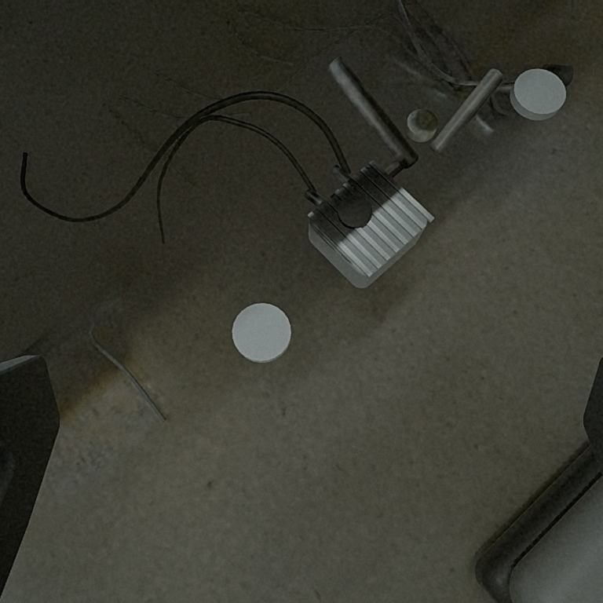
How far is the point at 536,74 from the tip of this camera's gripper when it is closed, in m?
0.616

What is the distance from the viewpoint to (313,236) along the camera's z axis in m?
0.528

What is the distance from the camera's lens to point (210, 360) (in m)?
0.836

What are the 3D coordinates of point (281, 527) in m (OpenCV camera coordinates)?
(-0.029, 0.323, 0.778)

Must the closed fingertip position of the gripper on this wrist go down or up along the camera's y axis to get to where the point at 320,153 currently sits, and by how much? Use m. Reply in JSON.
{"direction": "up", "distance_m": 0.266}

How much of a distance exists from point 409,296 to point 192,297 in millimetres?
344

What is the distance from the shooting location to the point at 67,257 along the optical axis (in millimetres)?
876

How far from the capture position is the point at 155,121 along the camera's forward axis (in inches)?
36.98

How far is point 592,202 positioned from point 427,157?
0.930 feet

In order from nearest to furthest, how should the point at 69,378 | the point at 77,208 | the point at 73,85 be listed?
the point at 69,378 < the point at 77,208 < the point at 73,85

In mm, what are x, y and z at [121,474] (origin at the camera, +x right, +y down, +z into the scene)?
(-263, 253, 794)

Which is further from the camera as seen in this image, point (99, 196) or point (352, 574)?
point (99, 196)

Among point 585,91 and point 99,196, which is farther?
point 585,91

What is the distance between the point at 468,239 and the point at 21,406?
2.876 ft

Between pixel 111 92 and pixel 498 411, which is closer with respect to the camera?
pixel 498 411

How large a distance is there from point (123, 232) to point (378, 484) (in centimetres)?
56.1

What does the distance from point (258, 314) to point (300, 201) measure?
42.5 centimetres

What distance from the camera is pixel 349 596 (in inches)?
29.77

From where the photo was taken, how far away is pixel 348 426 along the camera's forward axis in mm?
814

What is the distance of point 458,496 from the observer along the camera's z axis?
31.11 inches

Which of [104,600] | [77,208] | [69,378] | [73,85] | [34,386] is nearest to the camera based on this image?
[34,386]

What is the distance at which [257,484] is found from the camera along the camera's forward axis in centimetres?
79.2

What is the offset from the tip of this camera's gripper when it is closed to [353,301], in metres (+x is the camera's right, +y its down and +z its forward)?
(0.079, -0.014, 0.771)

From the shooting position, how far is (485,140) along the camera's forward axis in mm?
935

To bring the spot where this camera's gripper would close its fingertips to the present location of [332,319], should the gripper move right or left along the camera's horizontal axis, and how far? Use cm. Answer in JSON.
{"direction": "right", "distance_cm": 4.5}

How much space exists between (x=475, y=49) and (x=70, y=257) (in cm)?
79.3

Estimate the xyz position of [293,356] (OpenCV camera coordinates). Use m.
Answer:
(-0.013, 0.085, 0.839)
